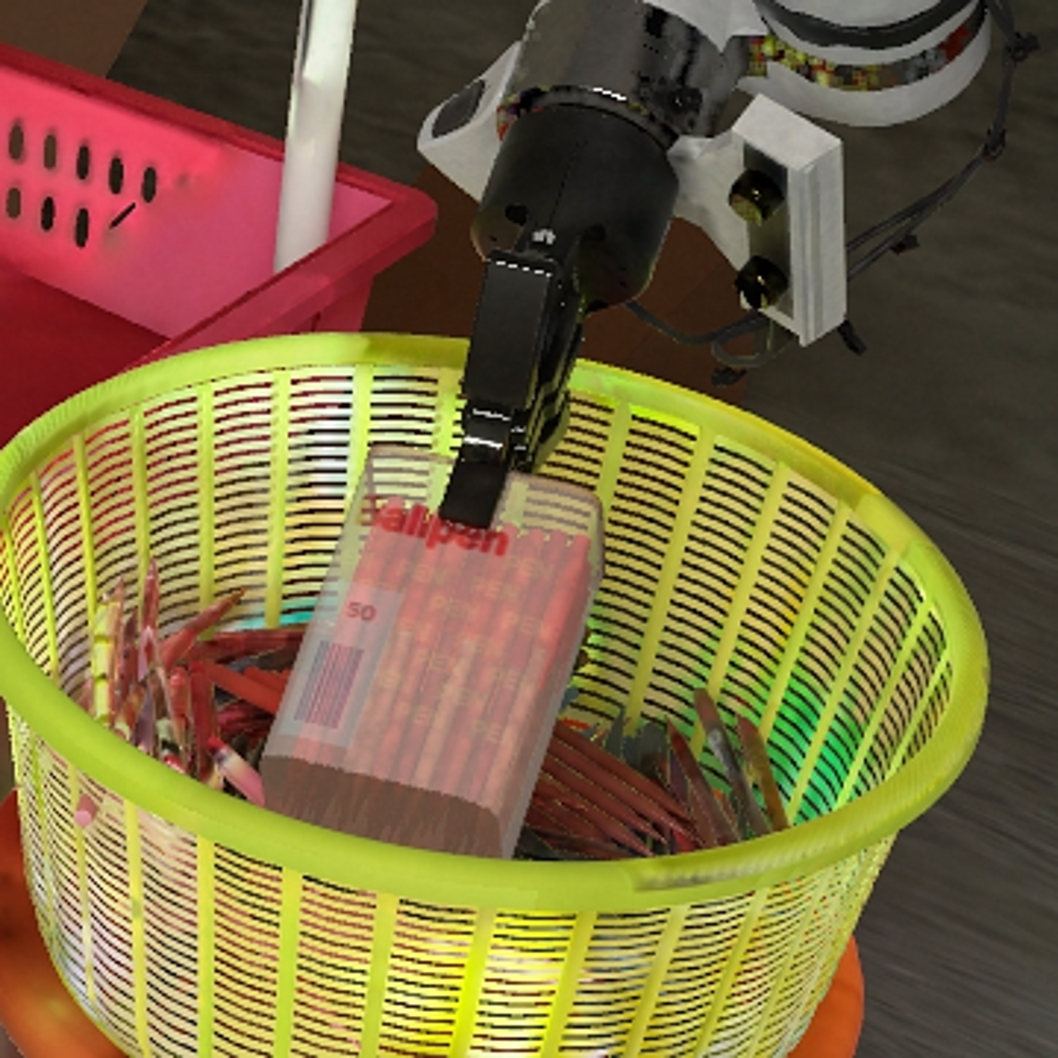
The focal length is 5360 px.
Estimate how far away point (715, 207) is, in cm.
215.8
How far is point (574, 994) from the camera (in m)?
2.027
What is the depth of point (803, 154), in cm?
209.1
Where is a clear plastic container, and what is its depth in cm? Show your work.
Pixel: (409, 706)
Opposite edges: (311, 611), (563, 693)
Size in pixels = √((563 − 311)² + (693 − 611)²) = 265 px
Physical size ≈ 10.6 cm
Depth = focal length × physical size ÷ size in pixels = 5360 × 10.6 ÷ 265 = 214.4 cm
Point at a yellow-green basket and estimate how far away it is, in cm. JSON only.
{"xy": [127, 762], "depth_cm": 200.6}
